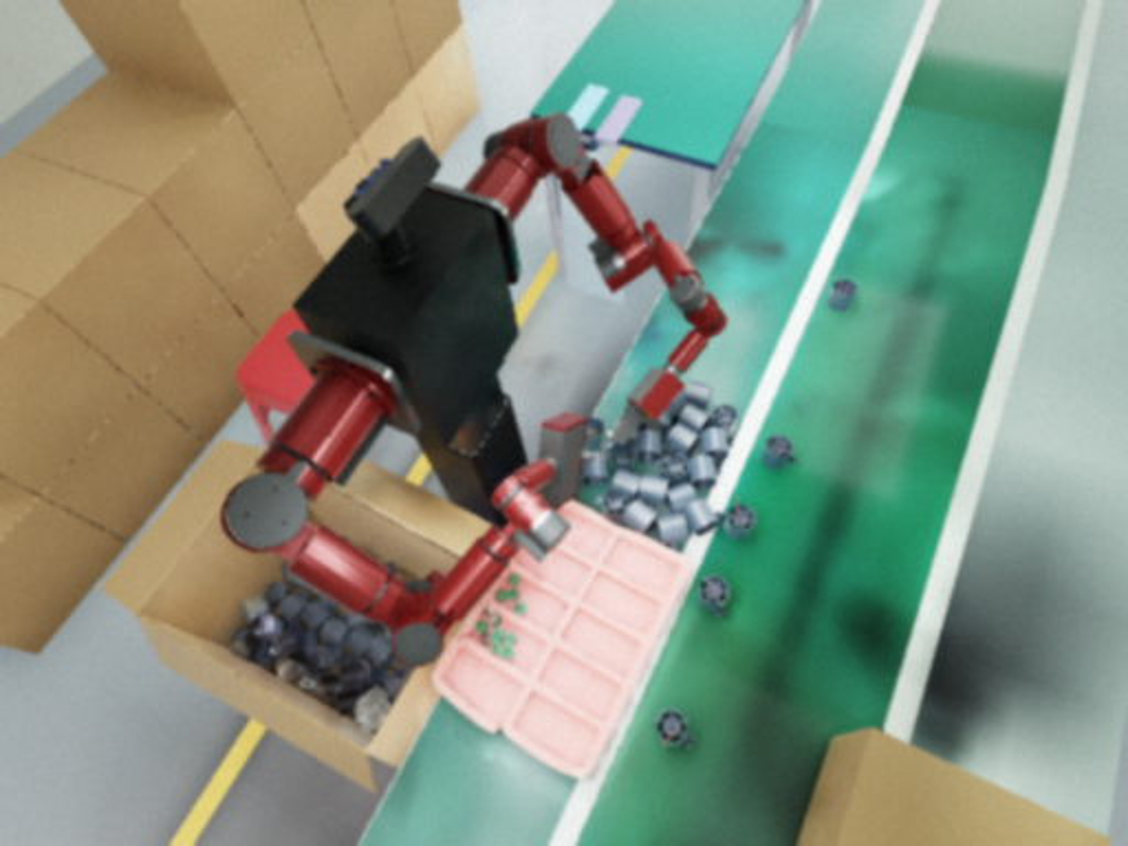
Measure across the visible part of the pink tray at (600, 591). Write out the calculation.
Actual size: about 42.7 cm
Opposite edges: (505, 735), (616, 525)
Size in the image = sqrt((616 - 505)^2 + (735 - 525)^2) = 238 px
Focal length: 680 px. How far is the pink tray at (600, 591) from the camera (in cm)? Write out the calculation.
Distance = focal length * actual size / size in the image = 680 * 42.7 / 238 = 122.0 cm
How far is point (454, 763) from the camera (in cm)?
117.5
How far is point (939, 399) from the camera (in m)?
1.45
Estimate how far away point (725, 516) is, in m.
1.32
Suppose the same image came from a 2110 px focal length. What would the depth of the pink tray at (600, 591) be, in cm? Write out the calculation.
Distance = focal length * actual size / size in the image = 2110 * 42.7 / 238 = 378.6 cm
